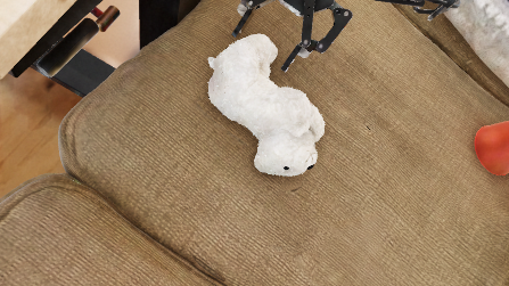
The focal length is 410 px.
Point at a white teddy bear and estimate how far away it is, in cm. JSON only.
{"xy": [284, 116], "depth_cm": 46.2}
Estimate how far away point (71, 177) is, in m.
0.48
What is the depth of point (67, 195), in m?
0.45
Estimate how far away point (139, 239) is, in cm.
45.8
